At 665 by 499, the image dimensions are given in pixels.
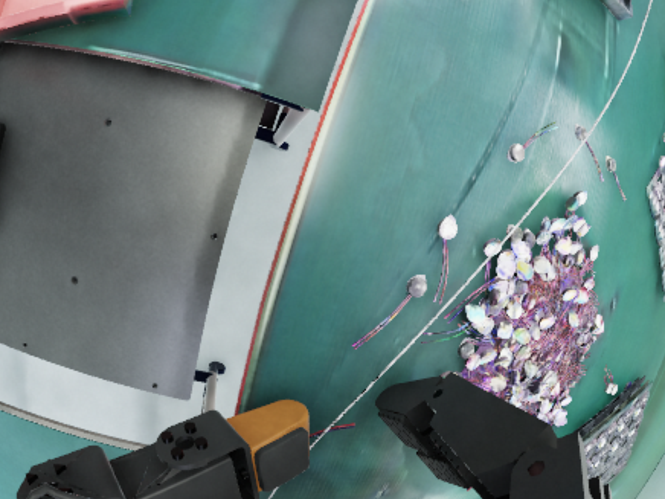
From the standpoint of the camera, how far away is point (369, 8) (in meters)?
0.113

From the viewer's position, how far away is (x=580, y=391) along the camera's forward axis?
7.26 inches

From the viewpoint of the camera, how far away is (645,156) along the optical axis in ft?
0.554

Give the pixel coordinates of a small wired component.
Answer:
(414, 286)

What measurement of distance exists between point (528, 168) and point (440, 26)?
0.237ft

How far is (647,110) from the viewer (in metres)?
0.165

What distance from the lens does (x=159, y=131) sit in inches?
16.84

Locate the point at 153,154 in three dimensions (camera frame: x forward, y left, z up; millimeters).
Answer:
(431, 241, 130)

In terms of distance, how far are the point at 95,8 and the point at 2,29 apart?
15.1cm

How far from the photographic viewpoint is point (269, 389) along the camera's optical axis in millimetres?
127

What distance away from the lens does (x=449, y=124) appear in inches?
5.04

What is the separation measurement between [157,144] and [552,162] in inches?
17.91

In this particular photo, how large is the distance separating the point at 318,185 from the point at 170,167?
0.396 m

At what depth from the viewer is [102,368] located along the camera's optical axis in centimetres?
45.5

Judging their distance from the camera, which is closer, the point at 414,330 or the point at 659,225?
the point at 414,330

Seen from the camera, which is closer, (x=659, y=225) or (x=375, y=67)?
(x=375, y=67)

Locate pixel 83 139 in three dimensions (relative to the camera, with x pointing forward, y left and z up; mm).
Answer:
(398, 346, 157)
